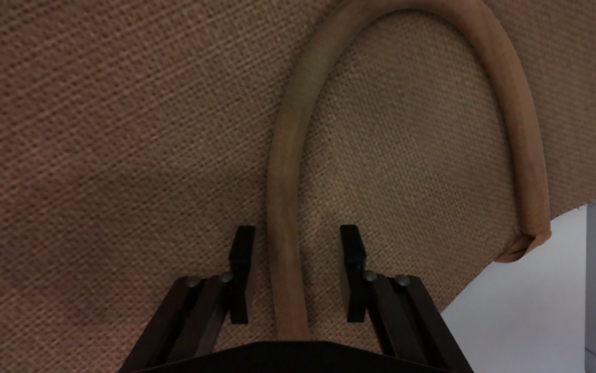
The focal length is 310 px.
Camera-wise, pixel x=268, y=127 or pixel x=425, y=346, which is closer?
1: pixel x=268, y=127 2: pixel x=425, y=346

2

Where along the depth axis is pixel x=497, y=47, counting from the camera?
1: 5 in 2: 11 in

1

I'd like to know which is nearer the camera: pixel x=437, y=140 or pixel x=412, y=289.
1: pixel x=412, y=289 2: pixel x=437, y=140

1

